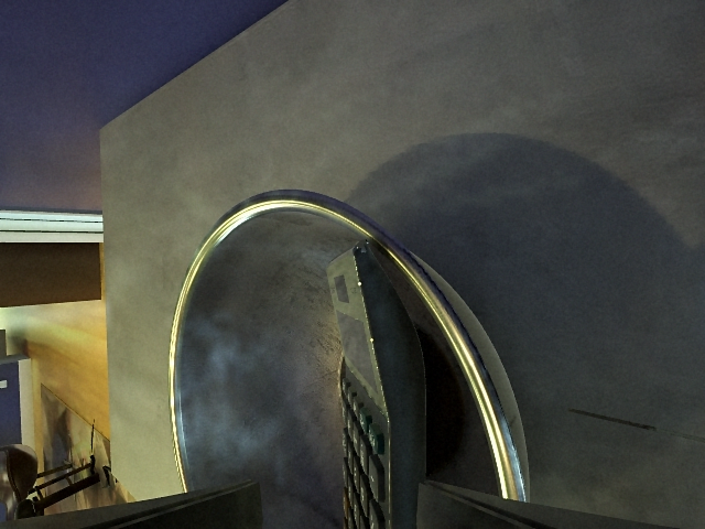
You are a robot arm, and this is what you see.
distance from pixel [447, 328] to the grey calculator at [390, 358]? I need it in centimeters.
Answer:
1.9 centimeters
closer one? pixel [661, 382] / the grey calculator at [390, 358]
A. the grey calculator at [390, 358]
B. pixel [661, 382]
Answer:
A
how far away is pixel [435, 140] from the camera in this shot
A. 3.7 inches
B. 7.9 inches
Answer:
B
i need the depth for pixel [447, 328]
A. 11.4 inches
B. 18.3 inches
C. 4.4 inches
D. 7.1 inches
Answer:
C
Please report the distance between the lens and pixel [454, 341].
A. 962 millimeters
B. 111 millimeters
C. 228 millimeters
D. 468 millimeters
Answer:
B
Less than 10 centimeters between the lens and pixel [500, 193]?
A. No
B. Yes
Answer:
A
